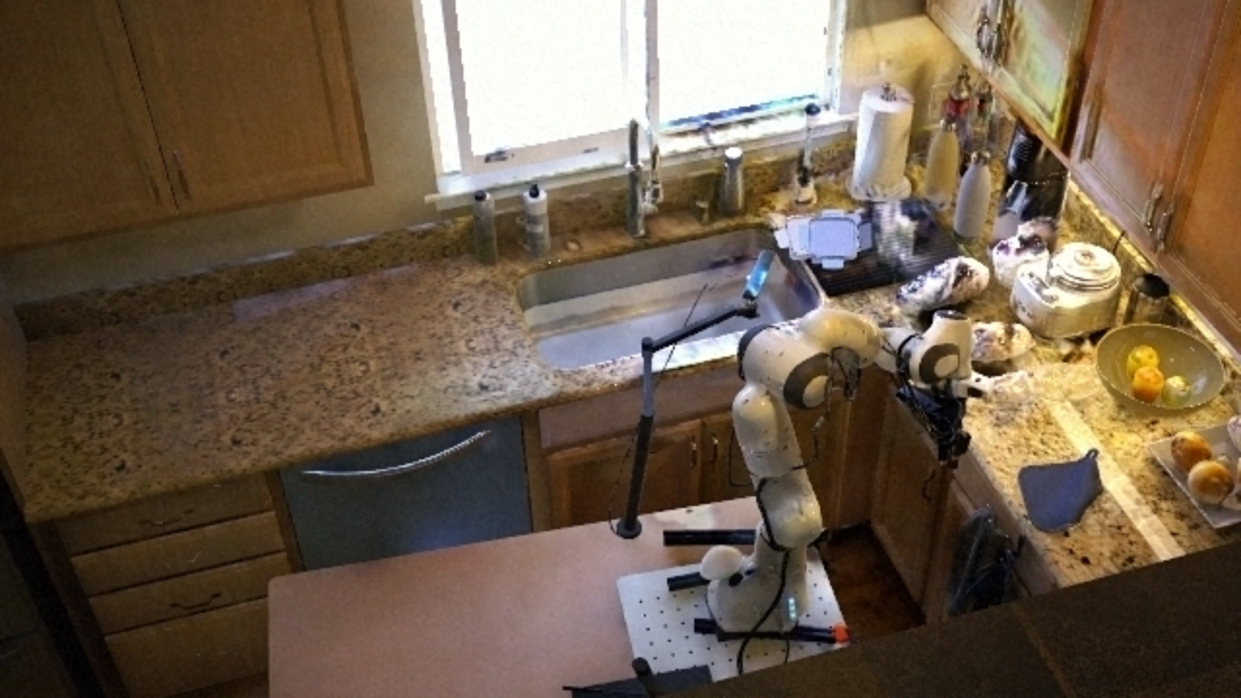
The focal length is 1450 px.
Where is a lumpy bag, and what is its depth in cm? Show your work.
Pixel: (956, 278)
Edges: (893, 298), (988, 271)
Size in pixels = √((988 − 893)² + (298 − 271)²) = 99 px
Actual size ≈ 25.3 cm
Depth = focal length × actual size / size in pixels = 1450 × 25.3 / 99 = 370.6 cm
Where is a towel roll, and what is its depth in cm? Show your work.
Pixel: (885, 123)
Edges: (857, 139), (907, 144)
Size in pixels = √((907 − 857)² + (144 − 139)²) = 50 px
Actual size ≈ 13.8 cm
Depth = focal length × actual size / size in pixels = 1450 × 13.8 / 50 = 400.2 cm
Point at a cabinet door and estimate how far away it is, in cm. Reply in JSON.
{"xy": [1162, 39], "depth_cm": 286.9}
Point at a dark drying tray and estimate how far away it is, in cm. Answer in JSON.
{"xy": [920, 249], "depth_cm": 386.4}
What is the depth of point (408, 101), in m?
3.600
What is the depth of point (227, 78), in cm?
309.0
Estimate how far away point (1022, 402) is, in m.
3.448
